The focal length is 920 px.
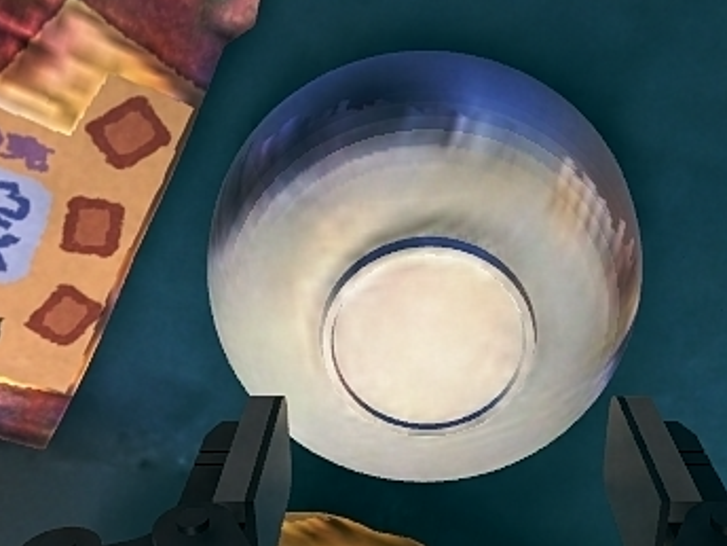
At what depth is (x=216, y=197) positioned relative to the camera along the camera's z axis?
25.9cm

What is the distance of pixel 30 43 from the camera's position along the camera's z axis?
0.23 metres

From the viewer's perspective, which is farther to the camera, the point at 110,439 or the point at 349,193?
the point at 110,439

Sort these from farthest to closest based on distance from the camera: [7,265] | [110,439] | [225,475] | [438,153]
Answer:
[110,439] → [7,265] → [438,153] → [225,475]

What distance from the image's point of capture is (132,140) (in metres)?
0.24

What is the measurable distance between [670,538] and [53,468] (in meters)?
0.21

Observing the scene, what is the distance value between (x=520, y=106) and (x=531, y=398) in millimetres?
73

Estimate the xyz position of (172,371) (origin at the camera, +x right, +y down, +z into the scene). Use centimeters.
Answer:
(-5.8, 3.0, 28.0)

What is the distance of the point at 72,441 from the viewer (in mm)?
291

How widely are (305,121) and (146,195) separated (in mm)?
51

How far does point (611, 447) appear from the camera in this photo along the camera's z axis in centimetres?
17.4

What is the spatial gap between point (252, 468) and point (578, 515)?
17.5 cm

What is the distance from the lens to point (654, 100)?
0.800 feet

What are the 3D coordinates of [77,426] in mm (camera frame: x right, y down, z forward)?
(-89, 48, 289)

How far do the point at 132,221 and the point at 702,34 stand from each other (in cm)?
15.8

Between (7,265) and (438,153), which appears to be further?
(7,265)

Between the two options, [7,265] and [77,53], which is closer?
[77,53]

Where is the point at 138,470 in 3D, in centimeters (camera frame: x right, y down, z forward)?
(-7.2, 6.3, 29.4)

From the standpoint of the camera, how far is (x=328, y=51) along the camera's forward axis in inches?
9.56

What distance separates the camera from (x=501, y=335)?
220 mm

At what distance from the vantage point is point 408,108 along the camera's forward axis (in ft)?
0.72

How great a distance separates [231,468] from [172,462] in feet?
0.49

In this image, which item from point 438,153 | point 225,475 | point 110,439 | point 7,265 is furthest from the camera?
point 110,439
